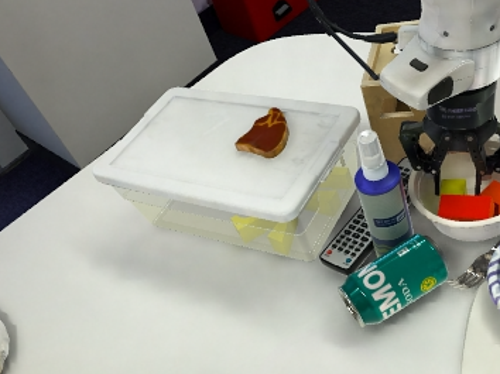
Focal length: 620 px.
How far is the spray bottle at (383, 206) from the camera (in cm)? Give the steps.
Actual size: about 5.0 cm
Opposite edges: (364, 213), (406, 200)
Size in pixels = sqrt((406 - 364)^2 + (213 - 200)^2) = 44 px
Depth = focal length * actual size / size in pixels = 620 * 5.0 / 44 = 70.5 cm
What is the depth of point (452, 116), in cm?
65.9
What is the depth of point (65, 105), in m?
2.109
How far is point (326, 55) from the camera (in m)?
1.120
